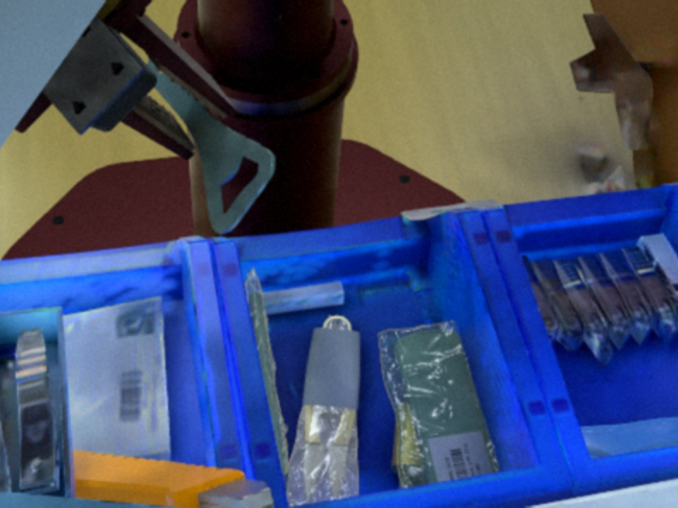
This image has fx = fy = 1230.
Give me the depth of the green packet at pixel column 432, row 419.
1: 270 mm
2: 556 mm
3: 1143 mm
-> 2: 556 mm
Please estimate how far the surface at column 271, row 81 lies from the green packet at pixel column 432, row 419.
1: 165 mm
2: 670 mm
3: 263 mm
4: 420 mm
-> 4: 420 mm
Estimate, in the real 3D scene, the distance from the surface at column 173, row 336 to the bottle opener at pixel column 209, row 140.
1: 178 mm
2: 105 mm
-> 1: 178 mm
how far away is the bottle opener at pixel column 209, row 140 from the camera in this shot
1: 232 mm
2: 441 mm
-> 2: 441 mm
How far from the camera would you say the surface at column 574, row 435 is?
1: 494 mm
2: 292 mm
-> 1: 494 mm
